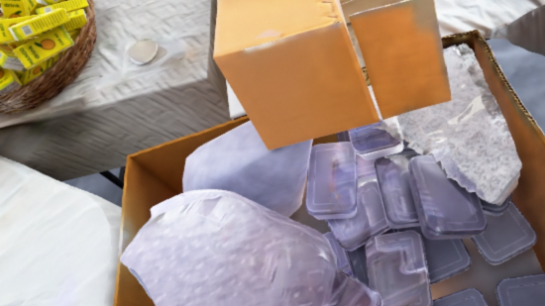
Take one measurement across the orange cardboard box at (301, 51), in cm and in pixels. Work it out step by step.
Real span ≈ 18.1 cm
Edges: (224, 76), (349, 36)
Span in pixels = √((349 − 224)² + (76 − 36)²) = 131 px
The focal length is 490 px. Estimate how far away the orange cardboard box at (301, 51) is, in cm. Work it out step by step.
Distance from the camera = focal length × real span ÷ span in pixels = 490 × 18.1 ÷ 131 = 67.7 cm
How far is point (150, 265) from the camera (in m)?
0.733
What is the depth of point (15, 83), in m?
1.157
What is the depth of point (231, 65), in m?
0.673
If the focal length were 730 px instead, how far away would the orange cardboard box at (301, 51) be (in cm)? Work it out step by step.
Distance from the camera = focal length × real span ÷ span in pixels = 730 × 18.1 ÷ 131 = 100.9 cm
